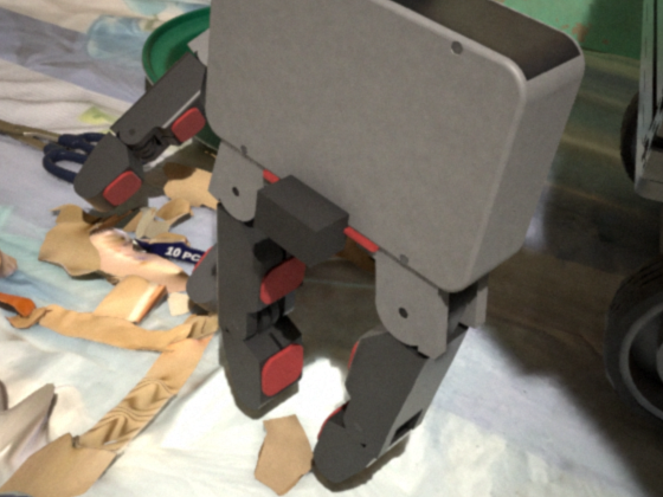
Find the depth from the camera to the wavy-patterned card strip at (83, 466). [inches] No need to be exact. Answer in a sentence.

Along the camera's viewing axis, the wavy-patterned card strip at (83, 466) is 21 in out.

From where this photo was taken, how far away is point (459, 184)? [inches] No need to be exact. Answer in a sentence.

The range from the camera to point (459, 184) is 14 in.

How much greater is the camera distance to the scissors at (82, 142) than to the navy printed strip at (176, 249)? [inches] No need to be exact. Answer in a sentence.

Compared with the navy printed strip at (176, 249), the scissors at (82, 142) are farther from the lens by 5 in.

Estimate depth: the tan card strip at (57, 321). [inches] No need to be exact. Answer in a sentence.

Seen from the camera, the tan card strip at (57, 321) lies at a depth of 26 in.

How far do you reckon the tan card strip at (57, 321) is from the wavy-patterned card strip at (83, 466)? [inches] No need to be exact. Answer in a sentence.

As the crow flies, the tan card strip at (57, 321) to the wavy-patterned card strip at (83, 466) is 6 in.

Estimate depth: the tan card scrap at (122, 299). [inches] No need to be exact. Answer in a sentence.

From the lens, the tan card scrap at (122, 299) is about 26 in away.

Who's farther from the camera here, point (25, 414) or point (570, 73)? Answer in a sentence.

Out of point (25, 414) and point (570, 73), the one further from the camera is point (25, 414).

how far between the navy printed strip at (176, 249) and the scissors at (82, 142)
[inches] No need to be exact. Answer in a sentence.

From the navy printed strip at (176, 249) to the scissors at (82, 142) it is 8 in.

